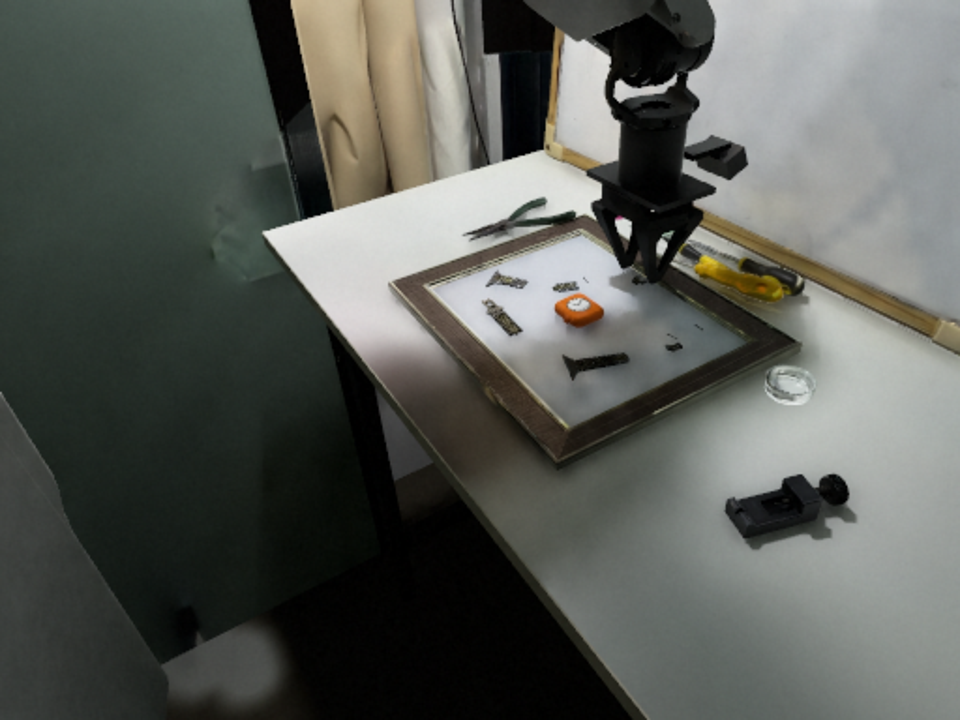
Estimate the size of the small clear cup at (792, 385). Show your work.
Physical size: about 4.2 cm
Endpoints: (765, 385), (817, 385)
Size in pixels = 817 - 765 = 52 px
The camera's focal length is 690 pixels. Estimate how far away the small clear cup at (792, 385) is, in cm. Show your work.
Distance from the camera = focal length * physical size / size in pixels = 690 * 4.2 / 52 = 55.7 cm
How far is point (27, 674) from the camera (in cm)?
20.9
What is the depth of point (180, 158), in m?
0.812
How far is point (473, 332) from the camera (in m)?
0.636
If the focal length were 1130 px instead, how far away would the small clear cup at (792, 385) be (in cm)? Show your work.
Distance from the camera = focal length * physical size / size in pixels = 1130 * 4.2 / 52 = 91.3 cm
